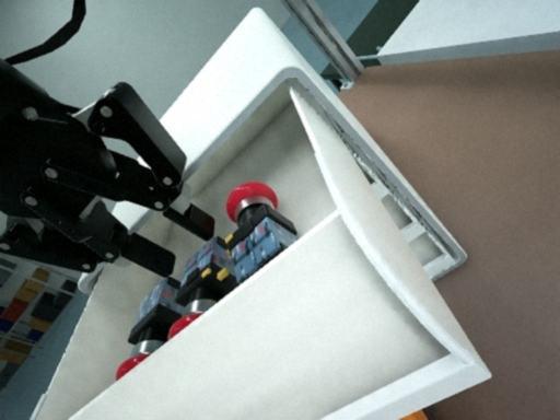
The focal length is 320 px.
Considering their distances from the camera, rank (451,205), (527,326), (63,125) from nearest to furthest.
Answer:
(63,125) → (527,326) → (451,205)

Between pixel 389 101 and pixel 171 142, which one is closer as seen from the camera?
pixel 171 142

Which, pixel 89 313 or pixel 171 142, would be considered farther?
pixel 89 313

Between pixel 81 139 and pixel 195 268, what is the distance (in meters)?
0.11

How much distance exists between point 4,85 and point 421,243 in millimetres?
379

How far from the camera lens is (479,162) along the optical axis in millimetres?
408

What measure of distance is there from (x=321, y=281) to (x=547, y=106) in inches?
16.63

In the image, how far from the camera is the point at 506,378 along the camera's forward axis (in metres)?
0.28

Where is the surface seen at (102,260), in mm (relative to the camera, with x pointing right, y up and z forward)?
(-126, -36, 229)

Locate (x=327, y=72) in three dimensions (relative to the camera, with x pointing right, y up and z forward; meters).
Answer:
(0.251, 0.724, 1.704)

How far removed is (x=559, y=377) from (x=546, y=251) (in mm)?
111

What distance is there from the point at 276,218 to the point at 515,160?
330 millimetres

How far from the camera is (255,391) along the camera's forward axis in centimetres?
15.4

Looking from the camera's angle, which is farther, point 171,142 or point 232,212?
point 232,212

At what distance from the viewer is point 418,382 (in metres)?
0.11

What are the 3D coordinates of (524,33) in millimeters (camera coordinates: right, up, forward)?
(364, 263, 481)

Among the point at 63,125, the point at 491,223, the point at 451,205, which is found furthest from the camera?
the point at 451,205

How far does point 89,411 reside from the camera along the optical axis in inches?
6.91

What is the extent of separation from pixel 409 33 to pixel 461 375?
2.610 feet

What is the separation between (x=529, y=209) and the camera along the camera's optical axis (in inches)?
13.21

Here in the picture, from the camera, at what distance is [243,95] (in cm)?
23.9

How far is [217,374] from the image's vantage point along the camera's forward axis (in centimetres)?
15.7

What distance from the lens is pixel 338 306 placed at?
5.23 inches
